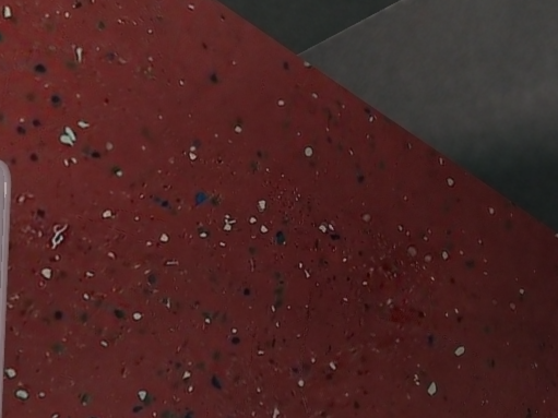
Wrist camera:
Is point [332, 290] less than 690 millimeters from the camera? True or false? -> True
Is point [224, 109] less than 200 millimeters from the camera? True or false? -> False
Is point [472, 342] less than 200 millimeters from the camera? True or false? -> False
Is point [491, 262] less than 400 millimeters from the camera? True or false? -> True
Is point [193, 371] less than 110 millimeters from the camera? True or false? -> False
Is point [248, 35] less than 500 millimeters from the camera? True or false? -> True
